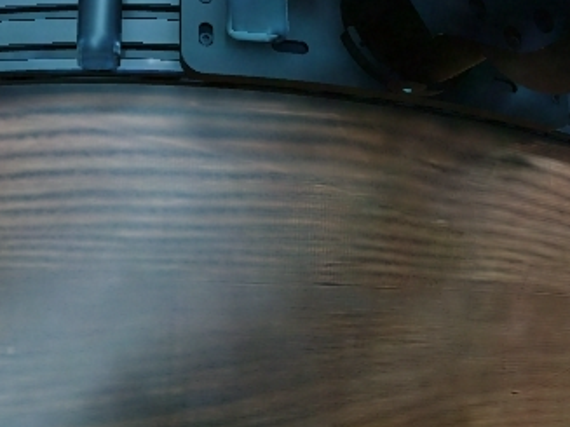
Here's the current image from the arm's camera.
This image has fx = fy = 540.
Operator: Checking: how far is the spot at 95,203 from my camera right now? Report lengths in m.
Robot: ~0.24 meters
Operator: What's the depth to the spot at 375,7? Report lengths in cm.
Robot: ~20 centimeters
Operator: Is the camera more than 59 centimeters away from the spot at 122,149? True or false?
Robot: false
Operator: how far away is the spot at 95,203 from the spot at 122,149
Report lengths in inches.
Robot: ~1 inch
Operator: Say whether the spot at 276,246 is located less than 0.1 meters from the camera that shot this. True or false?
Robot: false
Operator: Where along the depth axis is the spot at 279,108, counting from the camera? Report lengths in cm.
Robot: ~26 centimeters
